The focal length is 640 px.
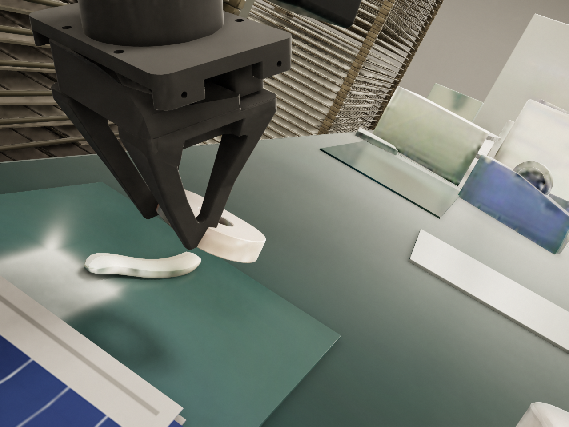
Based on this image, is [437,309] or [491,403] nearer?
[491,403]

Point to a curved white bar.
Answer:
(146, 265)

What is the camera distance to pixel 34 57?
0.596 meters

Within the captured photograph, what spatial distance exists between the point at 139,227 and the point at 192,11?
0.262 metres

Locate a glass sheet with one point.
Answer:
(397, 179)

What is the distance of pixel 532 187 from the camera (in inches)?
51.89

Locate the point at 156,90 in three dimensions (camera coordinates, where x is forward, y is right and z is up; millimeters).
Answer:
(218, -44, 42)

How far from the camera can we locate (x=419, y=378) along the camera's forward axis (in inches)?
18.62

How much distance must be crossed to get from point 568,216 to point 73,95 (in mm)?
1208

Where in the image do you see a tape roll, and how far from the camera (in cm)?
(223, 244), 30.4 cm

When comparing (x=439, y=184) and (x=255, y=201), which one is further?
(x=439, y=184)

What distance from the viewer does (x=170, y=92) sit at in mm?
219

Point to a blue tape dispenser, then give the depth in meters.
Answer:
[497, 186], 1.356 meters

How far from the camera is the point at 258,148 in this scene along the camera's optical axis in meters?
0.921

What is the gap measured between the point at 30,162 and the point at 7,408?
29.7cm

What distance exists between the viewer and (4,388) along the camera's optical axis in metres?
0.251

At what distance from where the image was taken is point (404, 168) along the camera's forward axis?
138.7cm

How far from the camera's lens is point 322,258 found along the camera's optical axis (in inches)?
24.20

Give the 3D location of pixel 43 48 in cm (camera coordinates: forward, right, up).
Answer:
(64.4, -24.3, 16.6)

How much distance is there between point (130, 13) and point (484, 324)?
0.539 m

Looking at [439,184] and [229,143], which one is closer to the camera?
[229,143]
